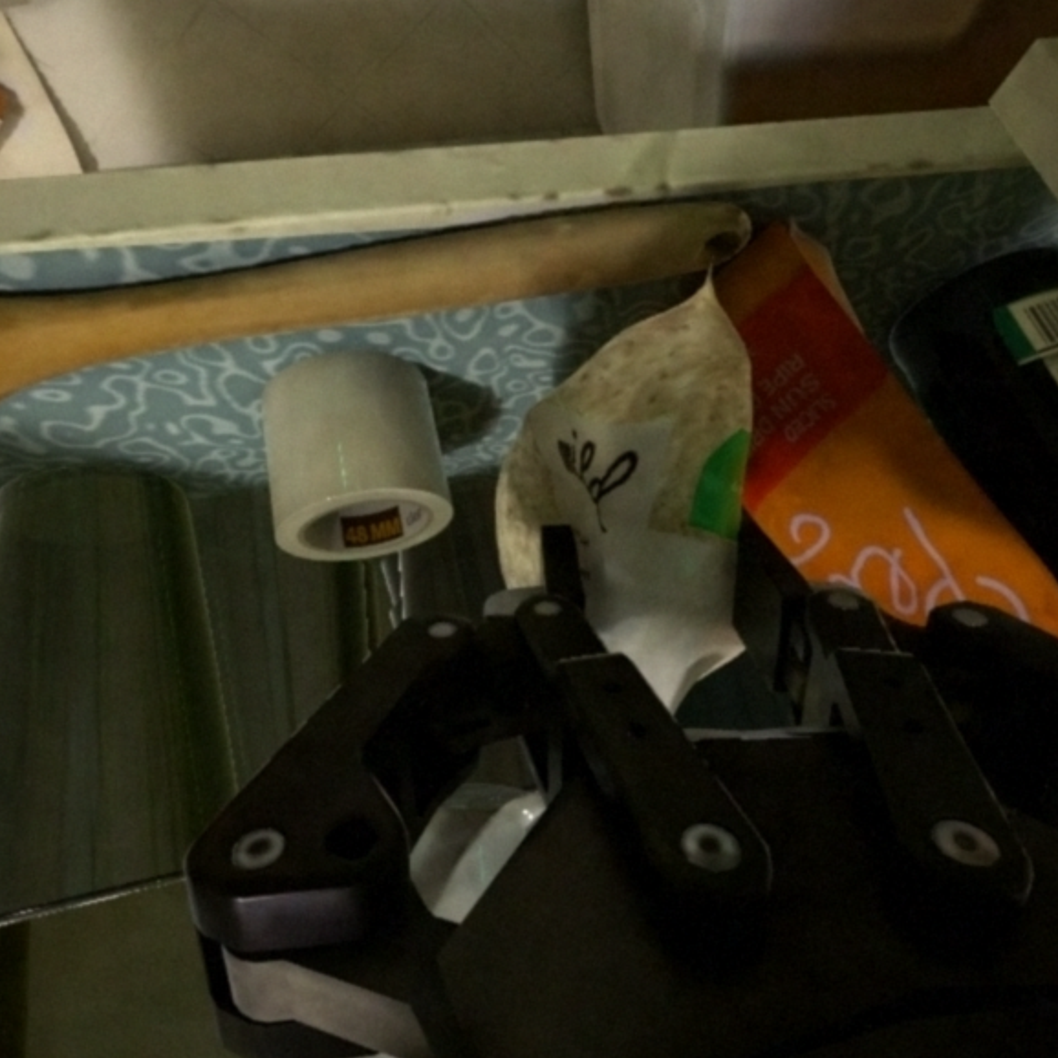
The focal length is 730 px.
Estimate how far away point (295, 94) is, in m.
0.54
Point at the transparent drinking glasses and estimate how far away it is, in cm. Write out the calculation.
Position in the image: (72, 654)
Edges: (66, 907), (143, 468)
Span in pixels = √((143 − 66)² + (907 − 468)²) = 446 px
True span ≈ 13.4 cm
Depth = focal length × true span / span in pixels = 730 × 13.4 / 446 = 21.9 cm
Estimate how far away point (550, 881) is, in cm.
7.8
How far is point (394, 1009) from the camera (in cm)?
7.2
